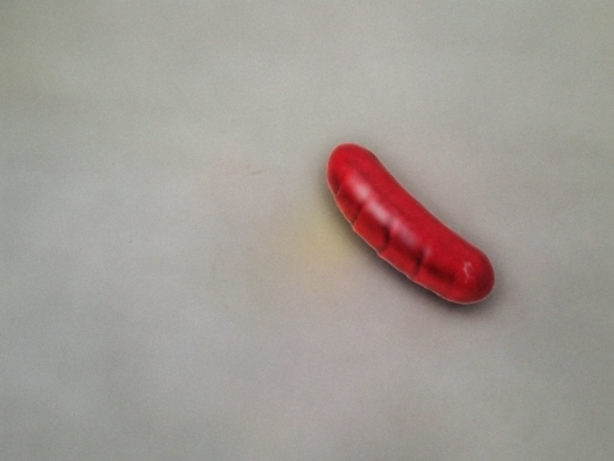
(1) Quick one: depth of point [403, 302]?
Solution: Around 36.1 centimetres.
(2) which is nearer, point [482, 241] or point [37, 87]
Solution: Point [482, 241].
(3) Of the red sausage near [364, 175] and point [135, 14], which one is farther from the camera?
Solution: Point [135, 14].
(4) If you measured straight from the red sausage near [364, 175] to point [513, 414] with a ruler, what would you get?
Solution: Around 11.7 centimetres.
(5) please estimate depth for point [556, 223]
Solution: Around 37.4 centimetres.
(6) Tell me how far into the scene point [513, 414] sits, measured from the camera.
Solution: Around 33.5 centimetres.
